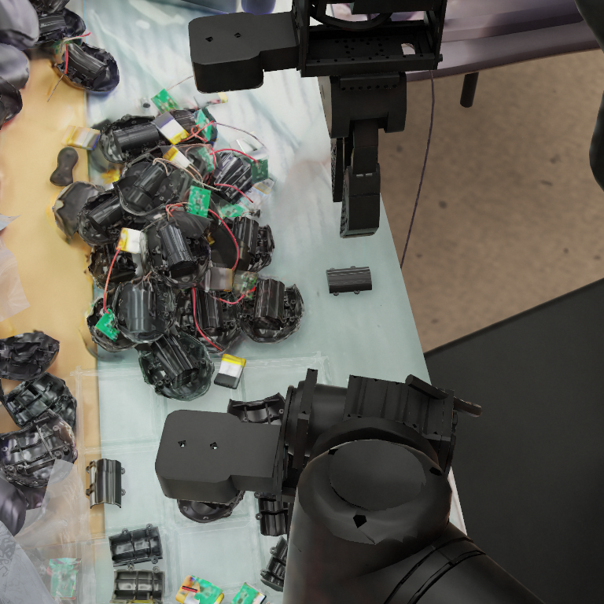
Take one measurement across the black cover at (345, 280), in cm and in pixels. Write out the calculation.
Actual size ≈ 3.8 cm
Edge pixels: (327, 282), (371, 279)
Size in the image = √((371 - 327)² + (282 - 279)²) = 44 px
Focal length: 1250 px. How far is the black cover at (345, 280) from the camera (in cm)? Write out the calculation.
Depth = focal length × actual size / size in the image = 1250 × 3.8 / 44 = 108.0 cm
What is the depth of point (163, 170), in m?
1.075
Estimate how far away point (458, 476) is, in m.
1.452
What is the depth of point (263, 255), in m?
1.088
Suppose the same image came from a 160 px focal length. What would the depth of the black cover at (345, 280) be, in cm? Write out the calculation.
Depth = focal length × actual size / size in the image = 160 × 3.8 / 44 = 13.8 cm
